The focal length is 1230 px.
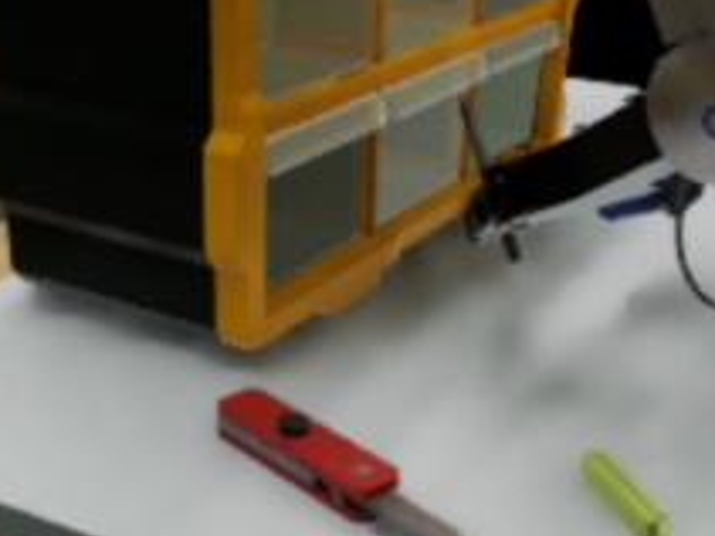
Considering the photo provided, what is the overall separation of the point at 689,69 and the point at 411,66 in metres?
0.244

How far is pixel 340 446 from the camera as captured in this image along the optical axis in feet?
1.623

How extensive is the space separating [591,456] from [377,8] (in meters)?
0.266

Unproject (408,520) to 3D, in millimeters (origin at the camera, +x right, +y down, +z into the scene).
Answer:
(19, 95, 458)

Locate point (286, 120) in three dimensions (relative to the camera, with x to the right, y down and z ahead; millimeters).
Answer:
(-34, -68, 581)

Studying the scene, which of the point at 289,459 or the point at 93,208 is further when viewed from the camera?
the point at 93,208

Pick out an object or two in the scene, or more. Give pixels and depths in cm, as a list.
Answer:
- knife [357, 500]: 46.7 cm
- light green block [635, 507]: 47.1 cm

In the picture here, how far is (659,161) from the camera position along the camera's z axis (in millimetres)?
489

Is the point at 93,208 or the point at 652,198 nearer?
the point at 93,208

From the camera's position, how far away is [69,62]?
1.916 ft

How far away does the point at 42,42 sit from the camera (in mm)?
589

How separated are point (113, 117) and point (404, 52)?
180 millimetres

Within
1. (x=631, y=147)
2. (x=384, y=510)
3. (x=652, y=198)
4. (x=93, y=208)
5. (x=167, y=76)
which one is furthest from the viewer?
(x=652, y=198)

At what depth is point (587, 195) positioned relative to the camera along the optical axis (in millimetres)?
524

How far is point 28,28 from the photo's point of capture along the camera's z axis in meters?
0.590

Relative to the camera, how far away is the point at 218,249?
0.562 meters

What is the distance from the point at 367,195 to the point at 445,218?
92mm

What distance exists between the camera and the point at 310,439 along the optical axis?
19.64 inches
